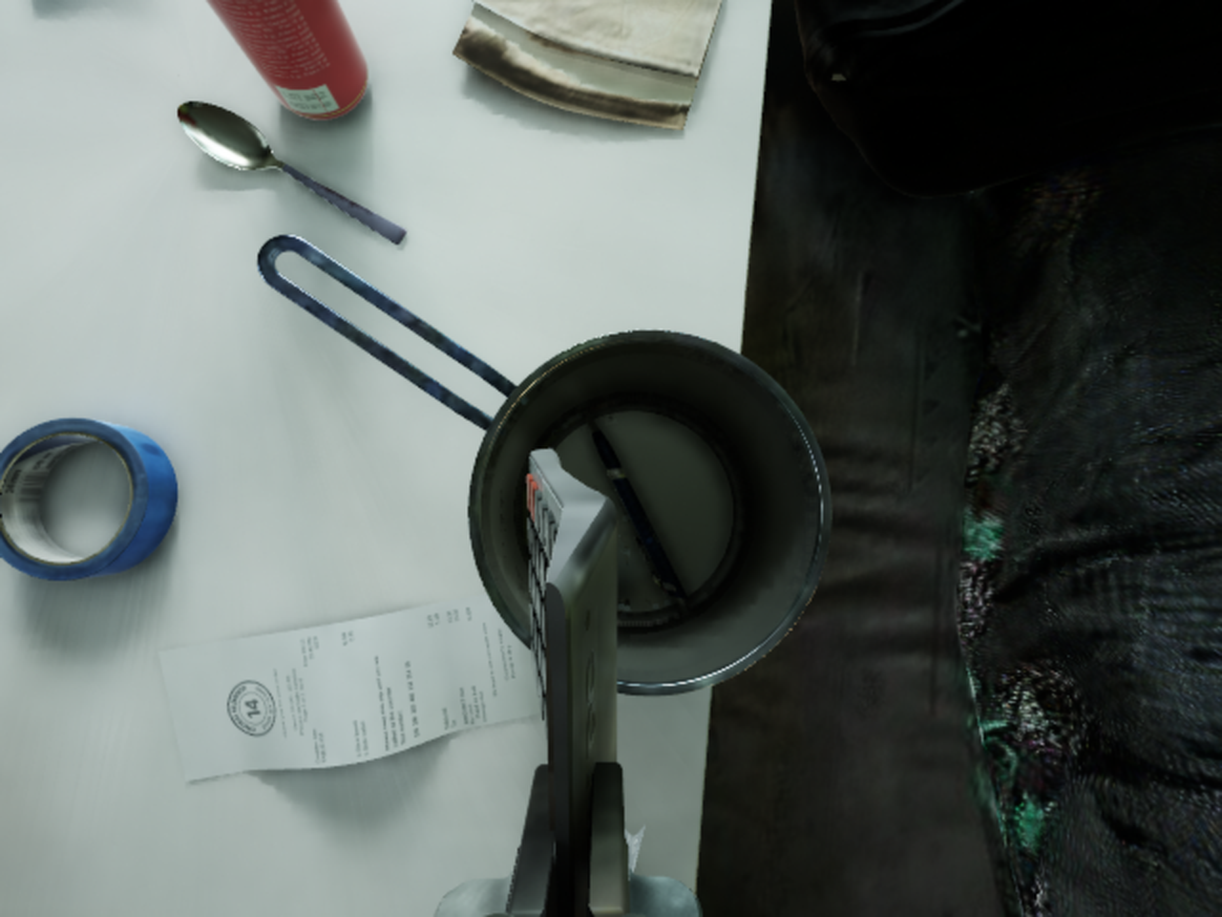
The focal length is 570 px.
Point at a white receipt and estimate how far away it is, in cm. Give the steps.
Location: (304, 698)
Edges: (339, 622), (364, 762)
Span in pixels = √((364 − 339)² + (762 − 622)²) = 142 px
Physical span ≈ 8.1 cm
Distance from the camera = focal length × physical span / span in pixels = 570 × 8.1 / 142 = 32.5 cm
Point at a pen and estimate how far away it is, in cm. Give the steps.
Location: (669, 587)
Edges: (586, 419), (683, 614)
Span in pixels = √((683 − 586)² + (614 − 419)²) = 218 px
Physical span ≈ 13.8 cm
Distance from the camera = focal length × physical span / span in pixels = 570 × 13.8 / 218 = 36.1 cm
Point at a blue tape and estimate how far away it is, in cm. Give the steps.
Location: (60, 434)
Edges: (88, 418), (88, 576)
Span in pixels = 576 − 418 = 158 px
Physical span ≈ 9.3 cm
Distance from the camera = focal length × physical span / span in pixels = 570 × 9.3 / 158 = 33.6 cm
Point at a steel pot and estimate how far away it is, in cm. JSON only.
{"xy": [720, 425], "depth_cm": 36.4}
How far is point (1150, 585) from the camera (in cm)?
46.6
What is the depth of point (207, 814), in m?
0.34
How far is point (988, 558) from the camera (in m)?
0.57
